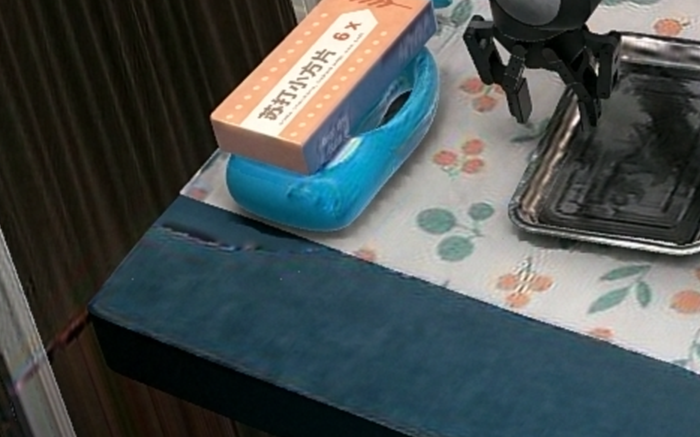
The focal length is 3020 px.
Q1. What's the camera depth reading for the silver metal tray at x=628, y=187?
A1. That's 2.56 m.

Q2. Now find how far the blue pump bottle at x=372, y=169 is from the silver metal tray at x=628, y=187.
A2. Roughly 0.22 m in a straight line.

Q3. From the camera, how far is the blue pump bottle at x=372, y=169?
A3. 2.58 m.

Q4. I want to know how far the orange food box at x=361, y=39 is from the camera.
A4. 2.62 m.

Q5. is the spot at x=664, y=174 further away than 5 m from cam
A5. No.

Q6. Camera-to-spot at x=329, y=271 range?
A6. Somewhere near 2.56 m.

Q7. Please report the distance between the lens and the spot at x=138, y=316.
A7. Depth: 2.57 m.

